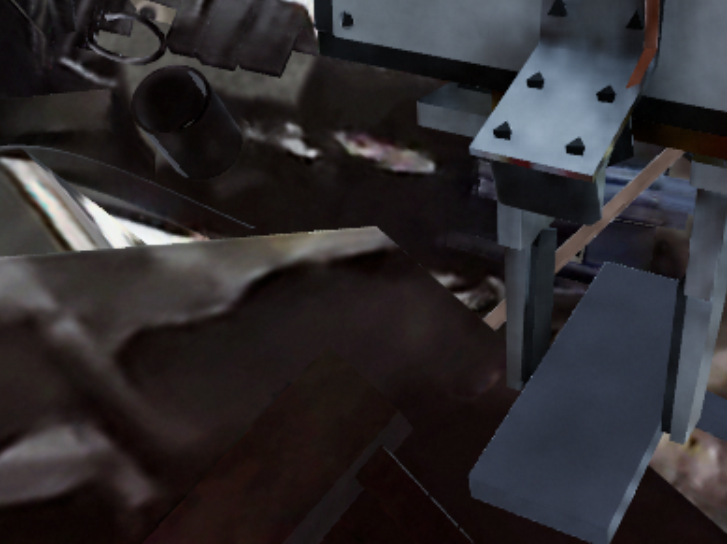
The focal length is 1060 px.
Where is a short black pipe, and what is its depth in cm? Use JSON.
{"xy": [165, 128], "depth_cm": 121.9}
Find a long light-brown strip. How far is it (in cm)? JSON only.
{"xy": [561, 257], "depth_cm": 58.3}
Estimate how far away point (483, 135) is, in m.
0.21
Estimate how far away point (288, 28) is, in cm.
117.5
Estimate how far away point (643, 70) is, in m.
0.22
